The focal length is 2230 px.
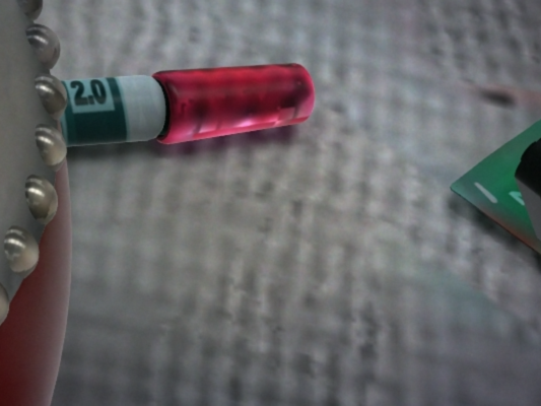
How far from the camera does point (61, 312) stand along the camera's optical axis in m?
0.387

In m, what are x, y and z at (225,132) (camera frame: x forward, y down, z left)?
(0.571, -0.018, 0.011)

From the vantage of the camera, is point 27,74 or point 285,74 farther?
point 285,74

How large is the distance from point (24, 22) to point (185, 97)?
6.39 inches

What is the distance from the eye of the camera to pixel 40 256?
0.369 metres

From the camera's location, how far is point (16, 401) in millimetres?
366

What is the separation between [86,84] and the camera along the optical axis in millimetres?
553

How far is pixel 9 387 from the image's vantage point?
0.362 metres

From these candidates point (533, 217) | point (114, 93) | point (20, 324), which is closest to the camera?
point (20, 324)

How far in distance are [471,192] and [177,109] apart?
83 millimetres

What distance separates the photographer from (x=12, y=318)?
1.176ft

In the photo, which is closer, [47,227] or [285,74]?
[47,227]

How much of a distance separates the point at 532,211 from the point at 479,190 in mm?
114

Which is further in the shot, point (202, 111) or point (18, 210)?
point (202, 111)

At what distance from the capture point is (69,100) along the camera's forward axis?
547 millimetres

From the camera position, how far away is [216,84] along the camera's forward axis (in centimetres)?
56.5

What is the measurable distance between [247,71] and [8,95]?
204mm

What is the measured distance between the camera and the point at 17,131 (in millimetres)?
371

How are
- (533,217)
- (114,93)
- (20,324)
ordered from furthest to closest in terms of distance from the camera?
1. (114,93)
2. (533,217)
3. (20,324)

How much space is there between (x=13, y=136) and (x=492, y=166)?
247 mm

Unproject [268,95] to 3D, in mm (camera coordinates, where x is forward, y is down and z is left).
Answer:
(572, -27, 1)

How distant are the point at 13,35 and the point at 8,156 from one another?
31 millimetres

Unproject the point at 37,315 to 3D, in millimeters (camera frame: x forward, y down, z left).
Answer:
(369, 19, 39)
